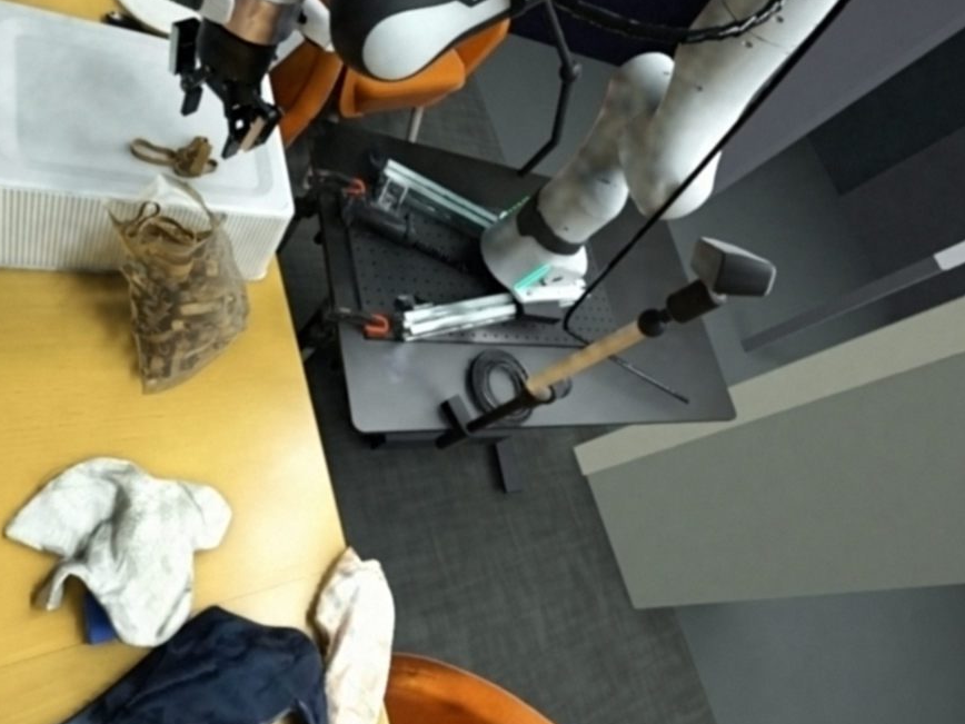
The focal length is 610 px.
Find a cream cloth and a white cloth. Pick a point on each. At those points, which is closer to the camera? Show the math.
Cream cloth: at (365, 622), depth ~ 78.6 cm
White cloth: at (148, 543), depth ~ 67.5 cm
Comparison: 67.5 < 78.6
Closer: white cloth
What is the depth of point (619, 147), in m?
0.855
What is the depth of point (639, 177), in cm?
80.8
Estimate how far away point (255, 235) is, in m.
0.837
